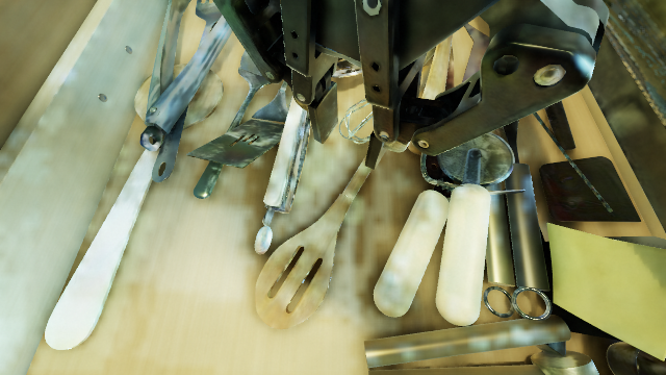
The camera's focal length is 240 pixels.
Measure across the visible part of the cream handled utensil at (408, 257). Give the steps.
True span ~ 13.8 cm
Edge pixels: (388, 316), (440, 167)
Span in pixels = sqrt((440 - 388)**2 + (316 - 167)**2) = 158 px
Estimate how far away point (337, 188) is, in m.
0.232
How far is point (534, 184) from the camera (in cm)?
22.2
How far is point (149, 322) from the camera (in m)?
0.195
